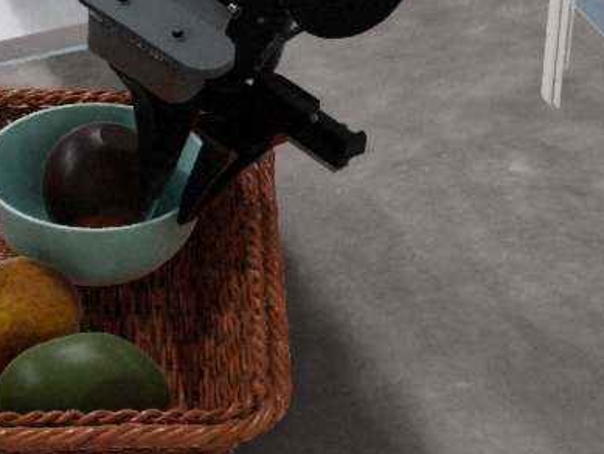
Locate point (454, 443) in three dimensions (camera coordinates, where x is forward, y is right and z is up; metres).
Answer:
(1.158, 0.074, -0.106)

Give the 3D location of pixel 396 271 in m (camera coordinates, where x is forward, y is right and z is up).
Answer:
(1.271, 0.051, -0.024)

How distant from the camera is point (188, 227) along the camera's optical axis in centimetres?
121.6

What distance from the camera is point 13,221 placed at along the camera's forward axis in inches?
46.86

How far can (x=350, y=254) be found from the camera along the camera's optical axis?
1.283 m

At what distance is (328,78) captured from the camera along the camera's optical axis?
1.428 metres

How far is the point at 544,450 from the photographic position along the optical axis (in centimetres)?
115.6

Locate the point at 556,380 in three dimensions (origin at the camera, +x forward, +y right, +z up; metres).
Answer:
(1.200, 0.129, -0.077)

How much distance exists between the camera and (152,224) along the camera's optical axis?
1183 mm

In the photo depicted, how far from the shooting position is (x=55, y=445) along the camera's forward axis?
105.9cm

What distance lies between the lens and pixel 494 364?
1.209m

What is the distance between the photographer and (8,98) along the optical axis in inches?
50.39
